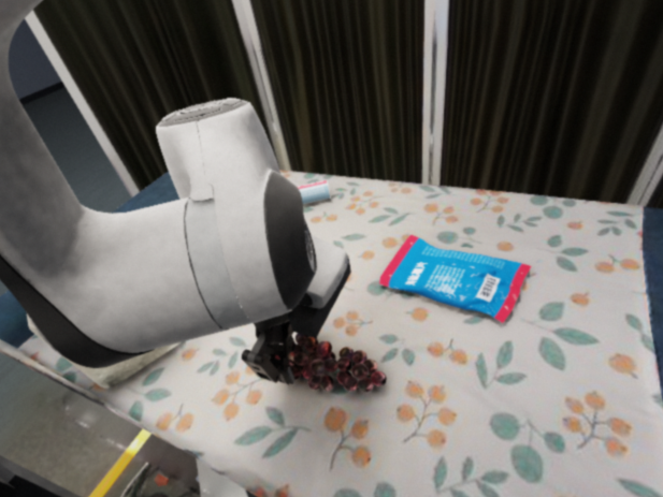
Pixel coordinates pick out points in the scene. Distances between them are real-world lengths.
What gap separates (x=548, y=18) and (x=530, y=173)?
393 millimetres

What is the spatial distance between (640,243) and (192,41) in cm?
119.9

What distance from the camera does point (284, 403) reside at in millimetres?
467

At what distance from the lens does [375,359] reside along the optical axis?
1.622 ft

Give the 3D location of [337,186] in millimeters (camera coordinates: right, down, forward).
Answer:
(14, -140, 833)

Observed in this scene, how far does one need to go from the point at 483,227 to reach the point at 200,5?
1.009 metres

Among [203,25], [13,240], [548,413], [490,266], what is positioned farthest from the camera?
[203,25]

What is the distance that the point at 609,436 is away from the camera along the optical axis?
38.7 cm

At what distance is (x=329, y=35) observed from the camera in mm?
1078

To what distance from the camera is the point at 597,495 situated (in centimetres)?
35.2

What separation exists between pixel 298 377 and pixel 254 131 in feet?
1.072

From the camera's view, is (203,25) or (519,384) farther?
(203,25)

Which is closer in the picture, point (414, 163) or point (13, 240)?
point (13, 240)

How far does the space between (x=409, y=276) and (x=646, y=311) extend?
305mm

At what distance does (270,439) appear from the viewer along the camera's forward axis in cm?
43.6

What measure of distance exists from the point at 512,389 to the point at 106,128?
48.45 inches

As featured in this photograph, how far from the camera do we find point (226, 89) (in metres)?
1.213

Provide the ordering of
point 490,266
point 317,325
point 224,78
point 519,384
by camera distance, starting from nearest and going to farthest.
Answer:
point 317,325 < point 519,384 < point 490,266 < point 224,78

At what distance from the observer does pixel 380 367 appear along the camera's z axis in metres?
0.484

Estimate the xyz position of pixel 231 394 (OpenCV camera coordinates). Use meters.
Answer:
(-0.132, 0.193, 0.487)

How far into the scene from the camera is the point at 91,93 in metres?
1.042

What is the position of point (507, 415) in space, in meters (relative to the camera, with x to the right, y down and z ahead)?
(0.197, 0.188, 0.416)
